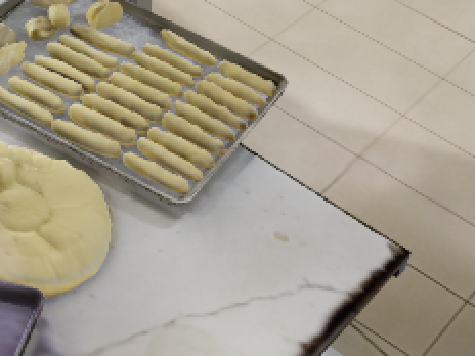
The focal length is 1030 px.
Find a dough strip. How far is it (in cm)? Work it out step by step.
Location: (101, 127)
Endpoints: (69, 109), (134, 141)
Apparent size = sqrt((134 - 69)^2 + (141 - 109)^2) = 72 px
True size: about 15.2 cm
Depth = focal length * true size / apparent size = 1030 * 15.2 / 72 = 217.4 cm
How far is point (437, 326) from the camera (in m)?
3.094
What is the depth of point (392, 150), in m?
3.610
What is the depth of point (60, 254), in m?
1.821
